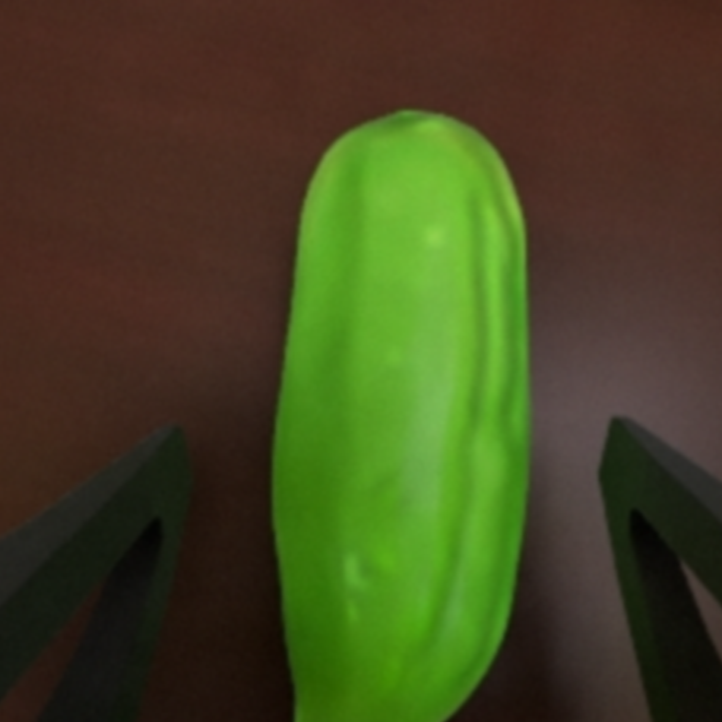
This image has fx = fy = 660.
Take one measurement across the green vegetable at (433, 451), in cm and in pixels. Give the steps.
True span ≈ 4.5 cm
Opposite edges: (273, 451), (528, 451)
Apparent span = 528 - 273 = 255 px
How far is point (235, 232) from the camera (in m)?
0.17
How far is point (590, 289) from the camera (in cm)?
16.3
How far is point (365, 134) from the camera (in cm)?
13.1
